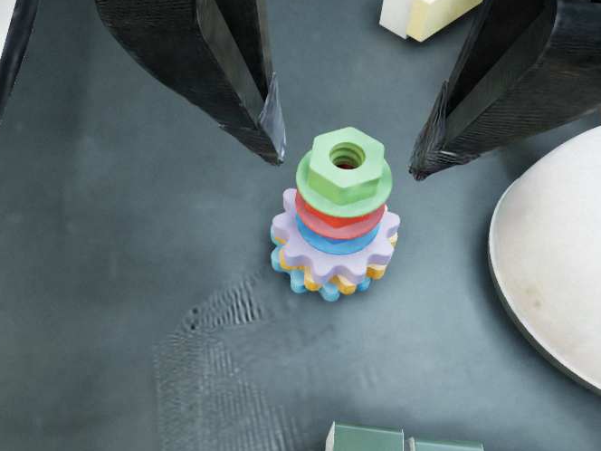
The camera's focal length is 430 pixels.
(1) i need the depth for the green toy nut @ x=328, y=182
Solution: 5.6 inches.
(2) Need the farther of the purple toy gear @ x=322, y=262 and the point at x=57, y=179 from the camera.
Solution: The point at x=57, y=179.
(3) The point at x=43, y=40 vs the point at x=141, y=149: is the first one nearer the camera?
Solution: No.
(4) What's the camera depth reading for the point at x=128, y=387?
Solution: 6.7 inches.
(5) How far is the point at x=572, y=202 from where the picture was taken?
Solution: 6.2 inches.
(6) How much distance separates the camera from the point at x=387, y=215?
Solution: 7.1 inches.
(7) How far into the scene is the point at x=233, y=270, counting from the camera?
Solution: 7.9 inches.
